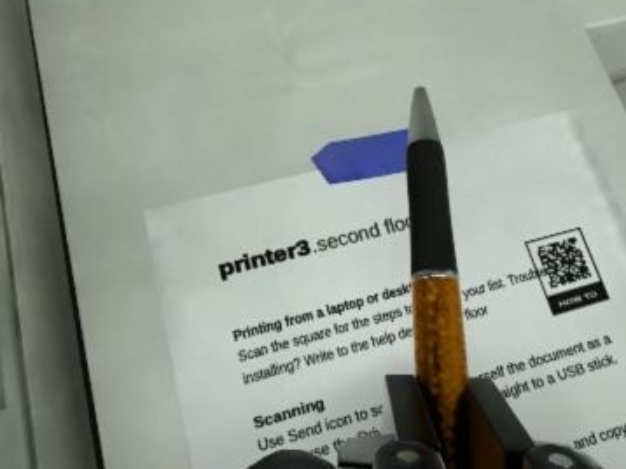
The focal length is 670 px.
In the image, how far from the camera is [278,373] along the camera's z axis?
285mm

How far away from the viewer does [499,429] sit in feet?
0.445

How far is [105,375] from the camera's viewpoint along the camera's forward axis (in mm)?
282

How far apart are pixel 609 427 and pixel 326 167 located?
16.5 cm

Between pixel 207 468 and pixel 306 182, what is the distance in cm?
12.6

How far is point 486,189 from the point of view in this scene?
0.313 metres

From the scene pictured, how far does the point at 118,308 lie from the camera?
29.0cm

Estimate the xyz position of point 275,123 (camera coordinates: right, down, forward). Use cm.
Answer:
(-1.8, -5.3, 31.7)

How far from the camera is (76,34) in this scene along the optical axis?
326mm

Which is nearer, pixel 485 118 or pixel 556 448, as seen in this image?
pixel 556 448

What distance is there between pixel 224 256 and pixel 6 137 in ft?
0.373

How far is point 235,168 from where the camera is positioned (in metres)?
0.310

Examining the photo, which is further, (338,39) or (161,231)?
(338,39)

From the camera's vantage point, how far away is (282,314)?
29.2 cm

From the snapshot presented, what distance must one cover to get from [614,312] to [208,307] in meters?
0.179

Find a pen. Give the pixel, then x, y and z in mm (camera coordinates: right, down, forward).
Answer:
[431,293], at (28, 14, 162)

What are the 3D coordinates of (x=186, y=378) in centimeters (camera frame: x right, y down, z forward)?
(-5.2, 5.8, 28.3)

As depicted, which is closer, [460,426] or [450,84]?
[460,426]
